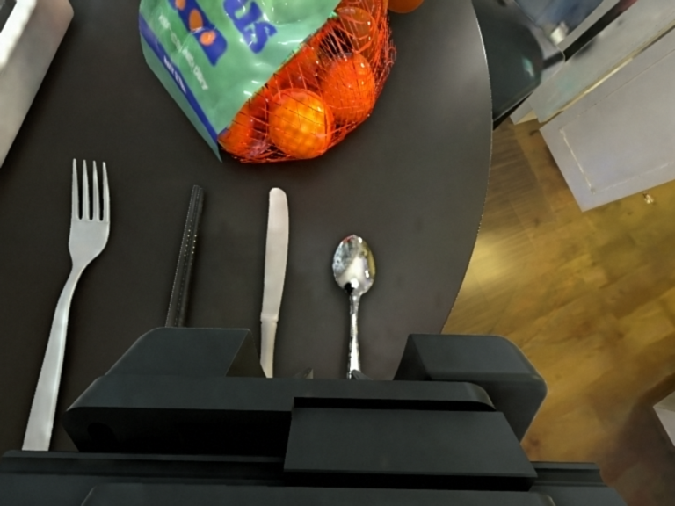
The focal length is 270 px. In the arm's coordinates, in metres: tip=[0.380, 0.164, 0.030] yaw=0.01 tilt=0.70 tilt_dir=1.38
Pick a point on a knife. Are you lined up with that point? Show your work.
Knife: at (272, 269)
Going straight down, the gripper lands at: (320, 359)
Offset right in the image ≈ -0.040 m
Offset up in the image ≈ 0.066 m
Image right, in the arm's axes = (cos(yaw), sin(yaw)) = (cos(0.01), sin(0.01)) = (1.000, 0.010)
Image up, in the arm's axes = (-sin(yaw), cos(yaw)) = (-0.010, 1.000)
Move = offset right × image right + offset up × image up = -0.040 × (1.000, 0.010) + 0.066 × (-0.010, 1.000) = (-0.041, 0.066) m
New position = tip + move = (0.380, 0.164) + (-0.041, 0.066) = (0.339, 0.230) m
Distance to move = √((-0.041)² + 0.066²) = 0.078 m
Lined up (within 0.02 m)? 0.078 ≥ 0.02, so no
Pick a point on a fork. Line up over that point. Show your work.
Fork: at (81, 250)
Going straight down, the gripper lands at: (320, 359)
Offset right in the image ≈ -0.172 m
Offset up in the image ≈ 0.074 m
Image right, in the arm's axes = (cos(yaw), sin(yaw)) = (cos(0.01), sin(0.01)) = (1.000, 0.010)
Image up, in the arm's axes = (-sin(yaw), cos(yaw)) = (-0.010, 1.000)
Move = offset right × image right + offset up × image up = -0.172 × (1.000, 0.010) + 0.074 × (-0.010, 1.000) = (-0.173, 0.072) m
New position = tip + move = (0.380, 0.164) + (-0.173, 0.072) = (0.207, 0.236) m
Distance to move = √((-0.173)² + 0.072²) = 0.187 m
Lined up already (within 0.02 m)? 0.187 ≥ 0.02, so no
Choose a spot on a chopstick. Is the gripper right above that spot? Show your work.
Chopstick: at (192, 247)
Going straight down, the gripper lands at: (320, 359)
Offset right in the image ≈ -0.100 m
Offset up in the image ≈ 0.080 m
Image right, in the arm's axes = (cos(yaw), sin(yaw)) = (cos(0.01), sin(0.01)) = (1.000, 0.010)
Image up, in the arm's axes = (-sin(yaw), cos(yaw)) = (-0.010, 1.000)
Move = offset right × image right + offset up × image up = -0.100 × (1.000, 0.010) + 0.080 × (-0.010, 1.000) = (-0.101, 0.079) m
New position = tip + move = (0.380, 0.164) + (-0.101, 0.079) = (0.279, 0.243) m
Distance to move = √((-0.101)² + 0.079²) = 0.128 m
Lined up (within 0.02 m)? 0.128 ≥ 0.02, so no
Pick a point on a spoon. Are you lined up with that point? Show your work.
Spoon: at (360, 262)
Going straight down, the gripper lands at: (320, 359)
Offset right in the image ≈ 0.029 m
Offset up in the image ≈ 0.076 m
Image right, in the arm's axes = (cos(yaw), sin(yaw)) = (cos(0.01), sin(0.01)) = (1.000, 0.010)
Image up, in the arm's axes = (-sin(yaw), cos(yaw)) = (-0.010, 1.000)
Move = offset right × image right + offset up × image up = 0.029 × (1.000, 0.010) + 0.076 × (-0.010, 1.000) = (0.028, 0.076) m
New position = tip + move = (0.380, 0.164) + (0.028, 0.076) = (0.408, 0.240) m
Distance to move = √(0.028² + 0.076²) = 0.081 m
Lined up (within 0.02 m)? 0.081 ≥ 0.02, so no
